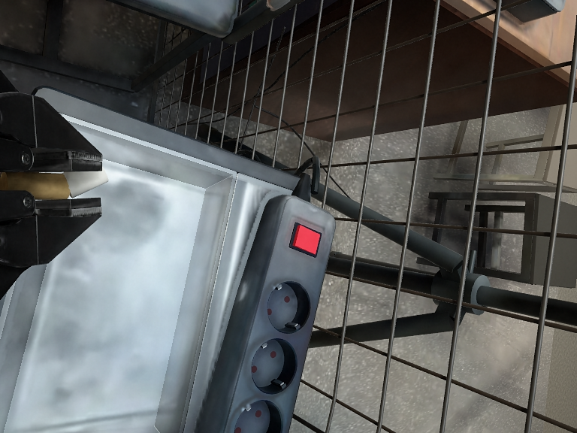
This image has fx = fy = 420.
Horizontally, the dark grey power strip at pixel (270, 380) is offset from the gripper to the right.
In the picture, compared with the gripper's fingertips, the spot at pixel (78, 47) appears higher.
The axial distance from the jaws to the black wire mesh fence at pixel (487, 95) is 17.3cm.
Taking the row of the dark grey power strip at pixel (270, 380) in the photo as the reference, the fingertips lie above it.
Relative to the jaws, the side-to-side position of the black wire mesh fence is 22.2cm to the right.
